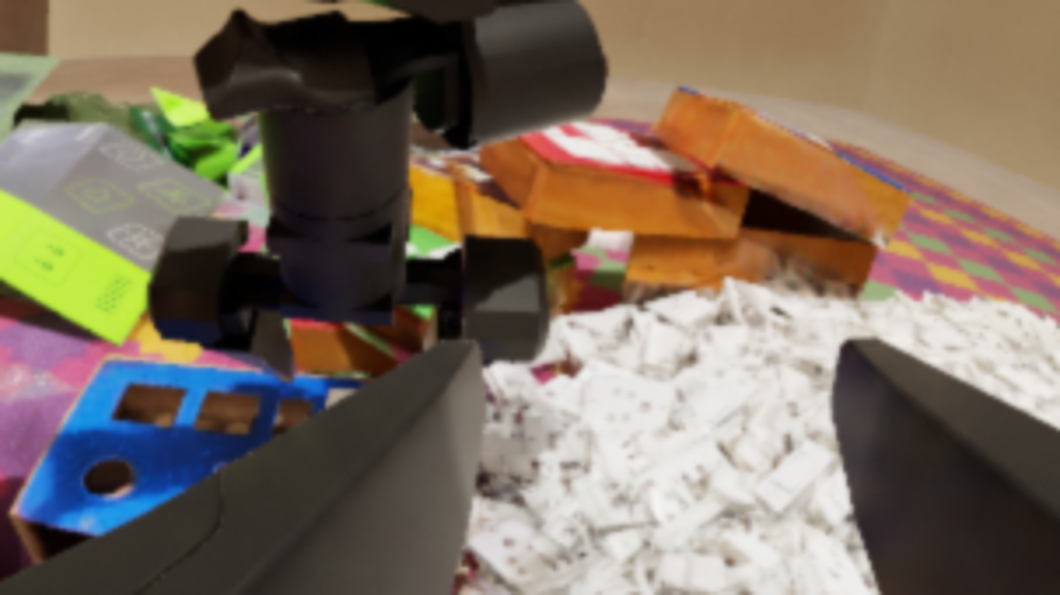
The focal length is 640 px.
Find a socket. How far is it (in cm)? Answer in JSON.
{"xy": [652, 407], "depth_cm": 39.5}
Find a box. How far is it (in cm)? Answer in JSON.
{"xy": [757, 148], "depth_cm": 47.3}
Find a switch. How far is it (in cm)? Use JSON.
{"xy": [722, 397], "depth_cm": 39.4}
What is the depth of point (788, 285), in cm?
57.5
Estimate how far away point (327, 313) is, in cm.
24.1
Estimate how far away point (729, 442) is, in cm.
37.2
